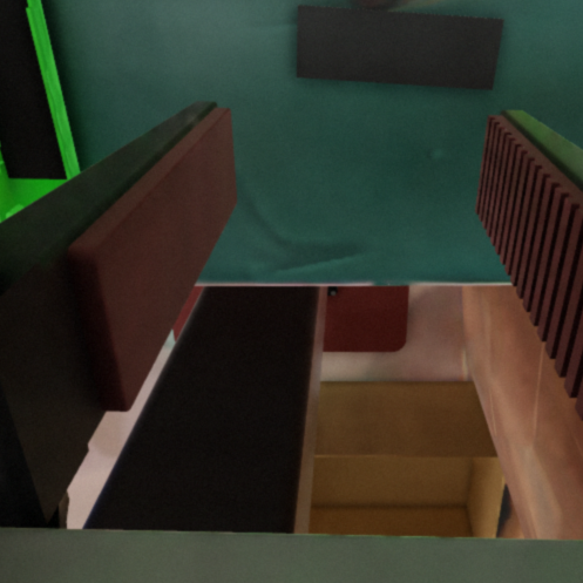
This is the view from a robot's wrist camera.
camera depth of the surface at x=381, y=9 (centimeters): 25
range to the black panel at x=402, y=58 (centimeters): 25
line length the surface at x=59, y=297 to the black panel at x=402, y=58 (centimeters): 24
